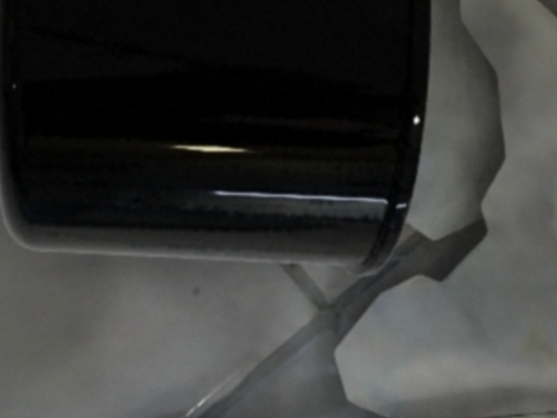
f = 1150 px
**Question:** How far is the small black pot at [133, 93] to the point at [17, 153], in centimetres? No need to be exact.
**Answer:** About 2 centimetres.

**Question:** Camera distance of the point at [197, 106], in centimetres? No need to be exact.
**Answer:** About 16 centimetres.

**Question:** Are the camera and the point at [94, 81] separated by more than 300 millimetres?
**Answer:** No.

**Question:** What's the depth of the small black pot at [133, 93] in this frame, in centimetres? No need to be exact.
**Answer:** About 16 centimetres.

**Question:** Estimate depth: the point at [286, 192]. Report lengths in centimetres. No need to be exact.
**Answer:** About 17 centimetres.

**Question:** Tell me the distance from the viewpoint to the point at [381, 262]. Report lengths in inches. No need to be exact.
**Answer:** About 7 inches.

